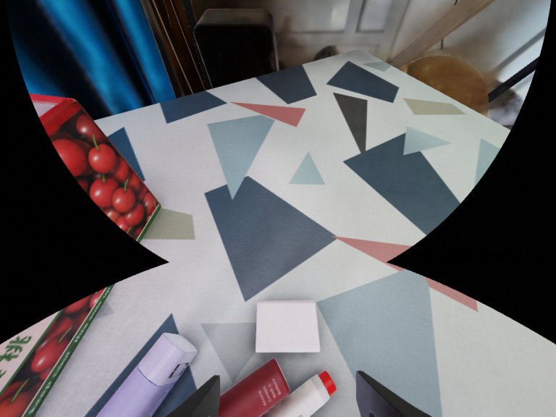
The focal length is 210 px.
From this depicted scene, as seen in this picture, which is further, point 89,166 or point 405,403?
point 89,166

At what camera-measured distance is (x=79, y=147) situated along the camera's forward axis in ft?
0.467

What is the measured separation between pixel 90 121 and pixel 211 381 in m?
0.178

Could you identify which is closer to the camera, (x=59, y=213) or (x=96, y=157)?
(x=59, y=213)

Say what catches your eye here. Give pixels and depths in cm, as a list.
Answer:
- white block (293,316): 15.6 cm
- lavender tube (166,360): 13.0 cm

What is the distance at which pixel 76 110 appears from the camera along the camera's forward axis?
13.7 cm

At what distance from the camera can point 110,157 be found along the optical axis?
0.166m

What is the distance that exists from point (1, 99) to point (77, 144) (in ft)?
0.591

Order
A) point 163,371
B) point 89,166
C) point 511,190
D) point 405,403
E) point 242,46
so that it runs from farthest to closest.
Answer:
point 242,46, point 89,166, point 163,371, point 405,403, point 511,190

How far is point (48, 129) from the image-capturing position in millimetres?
124

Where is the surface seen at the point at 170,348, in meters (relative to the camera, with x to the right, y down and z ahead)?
(-0.067, 0.088, 0.133)

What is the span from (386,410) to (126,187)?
0.728 ft

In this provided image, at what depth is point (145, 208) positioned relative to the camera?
0.212m

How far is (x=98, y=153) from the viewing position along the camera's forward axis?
0.156 m

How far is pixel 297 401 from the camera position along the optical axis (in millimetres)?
135

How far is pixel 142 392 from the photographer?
0.122m

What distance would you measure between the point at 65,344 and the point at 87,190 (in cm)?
11.4

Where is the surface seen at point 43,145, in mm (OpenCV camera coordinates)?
(-13, -4, 12)
